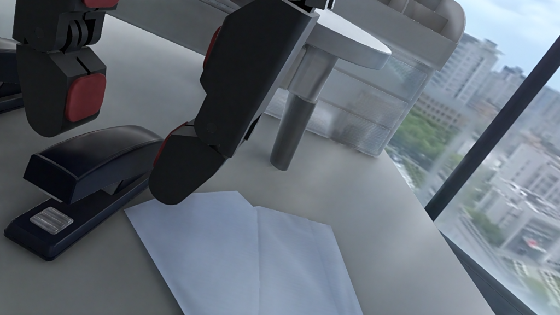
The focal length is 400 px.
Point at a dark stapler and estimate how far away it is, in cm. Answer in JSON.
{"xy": [95, 166], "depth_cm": 21.1}
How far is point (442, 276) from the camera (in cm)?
39.1
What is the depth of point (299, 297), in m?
0.273
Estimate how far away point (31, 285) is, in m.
0.199
